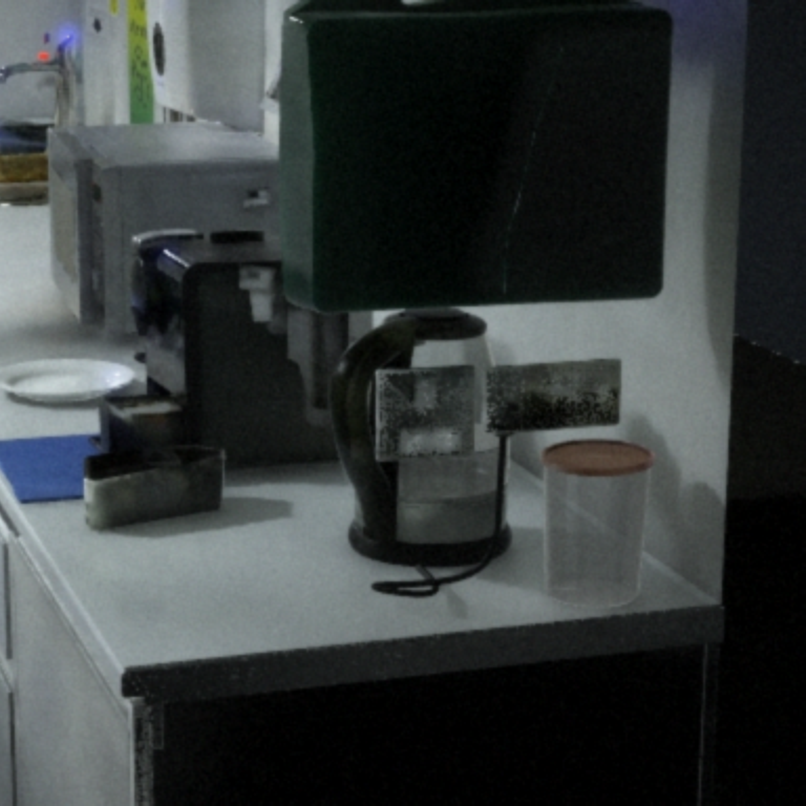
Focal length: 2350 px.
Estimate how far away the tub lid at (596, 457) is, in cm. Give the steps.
Real size ≈ 10.6 cm
Edge pixels: (539, 457), (654, 457)
Size in pixels = 654 - 539 = 115 px
Distance = focal length * real size / size in pixels = 2350 * 10.6 / 115 = 216.6 cm
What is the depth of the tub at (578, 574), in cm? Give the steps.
Real size ≈ 12.7 cm
Edge pixels: (594, 606), (597, 476)
Size in pixels = sqrt((597 - 594)^2 + (606 - 476)^2) = 130 px
Distance = focal length * real size / size in pixels = 2350 * 12.7 / 130 = 229.6 cm
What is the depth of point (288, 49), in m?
2.035
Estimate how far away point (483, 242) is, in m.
2.046
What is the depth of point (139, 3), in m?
4.309
